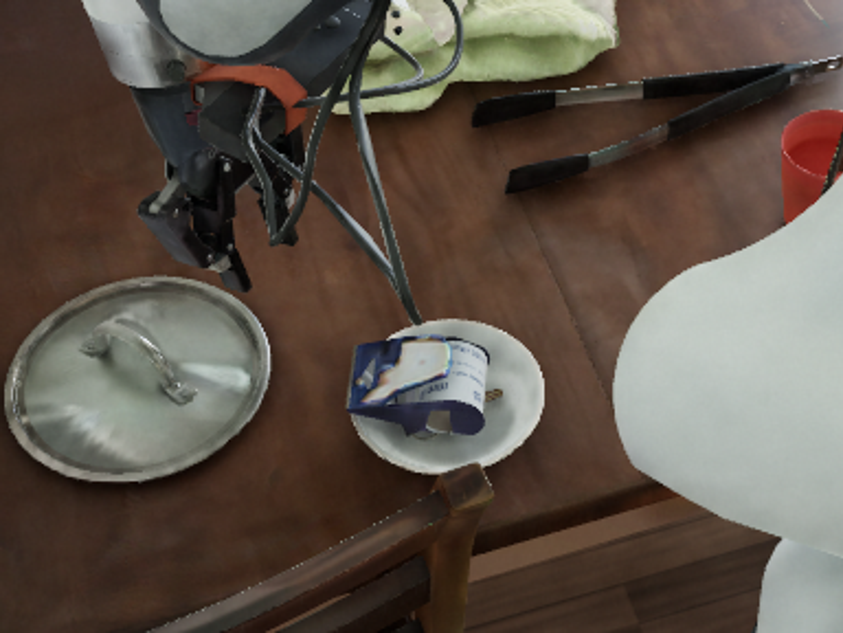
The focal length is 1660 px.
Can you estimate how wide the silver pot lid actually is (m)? 0.19 meters
